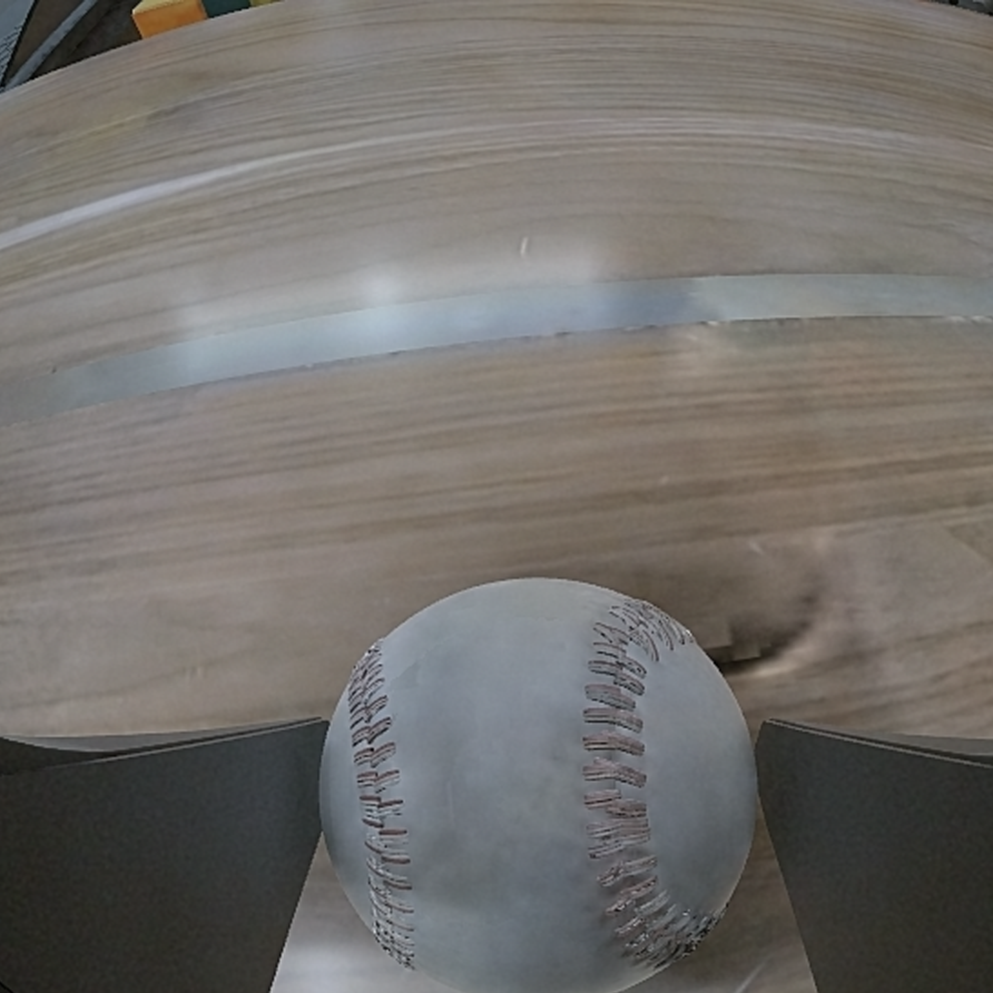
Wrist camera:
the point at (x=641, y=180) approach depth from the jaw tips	17.4 centimeters
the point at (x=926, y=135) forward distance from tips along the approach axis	21.8 centimeters
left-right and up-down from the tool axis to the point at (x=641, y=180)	right: 3.2 centimeters and up: 8.0 centimeters
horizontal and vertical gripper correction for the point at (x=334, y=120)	left: 8.7 centimeters and up: 10.7 centimeters
